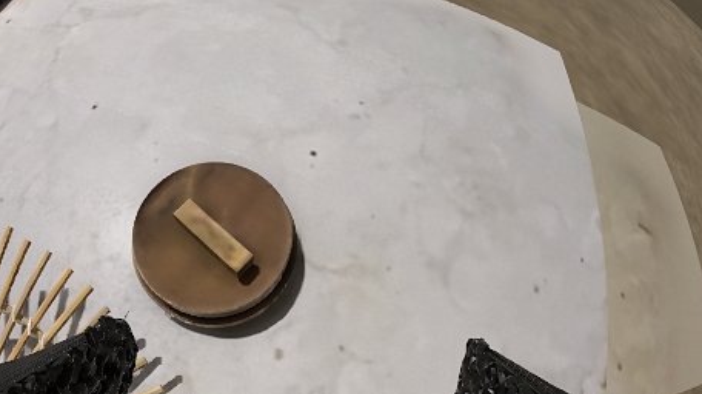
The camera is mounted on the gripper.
**Question:** Is the brown round disc seen at x=200, y=230 positioned less than 70mm from the arm's fingertips? Return JSON.
**Answer:** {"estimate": false}

**Question:** Fingertips to point x=265, y=260: how far? Report lengths in mm. Return JSON.
**Answer:** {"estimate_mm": 147}

**Question:** To grab point x=251, y=268, do I steer left or right? Return JSON.
**Answer:** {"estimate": "left"}

